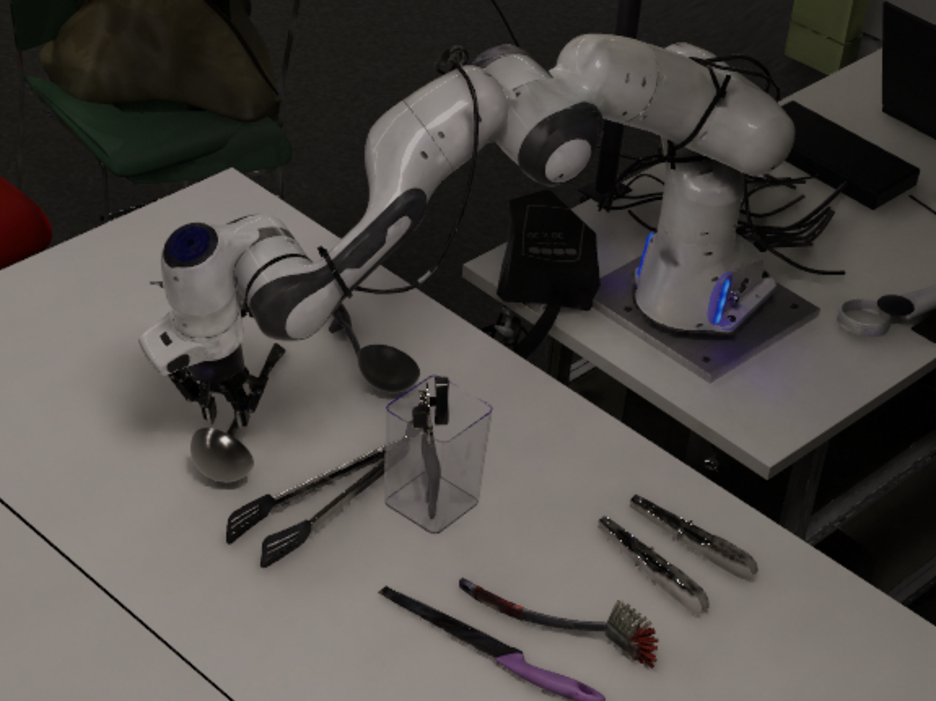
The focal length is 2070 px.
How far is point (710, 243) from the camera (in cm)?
293.6
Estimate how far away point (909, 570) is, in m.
3.682
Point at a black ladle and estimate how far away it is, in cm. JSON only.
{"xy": [388, 374], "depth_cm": 287.9}
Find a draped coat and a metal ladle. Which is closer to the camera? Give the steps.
Draped coat: pixel (113, 39), depth ≈ 396.3 cm
Metal ladle: pixel (236, 464), depth ≈ 271.7 cm
Comparison: 271.7 < 396.3
Closer: metal ladle
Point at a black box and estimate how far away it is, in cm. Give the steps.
Pixel: (536, 233)
Endpoints: (501, 270), (600, 283)
Apparent span = √((600 - 501)² + (283 - 270)²) = 100 px
True span ≈ 14.9 cm
Distance = focal length × true span / apparent span = 2070 × 14.9 / 100 = 308.4 cm
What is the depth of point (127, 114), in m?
3.980
